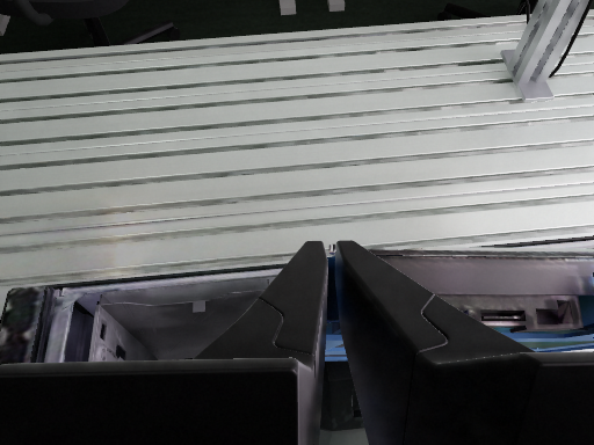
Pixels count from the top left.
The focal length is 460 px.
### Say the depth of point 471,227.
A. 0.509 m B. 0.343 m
A. 0.509 m

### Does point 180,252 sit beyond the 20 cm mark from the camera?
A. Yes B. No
A. Yes

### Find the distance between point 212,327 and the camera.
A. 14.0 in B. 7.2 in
A. 14.0 in

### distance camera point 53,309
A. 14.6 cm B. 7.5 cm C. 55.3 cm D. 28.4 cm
D. 28.4 cm

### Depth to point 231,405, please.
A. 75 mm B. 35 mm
B. 35 mm

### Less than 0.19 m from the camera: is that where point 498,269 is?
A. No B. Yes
B. Yes

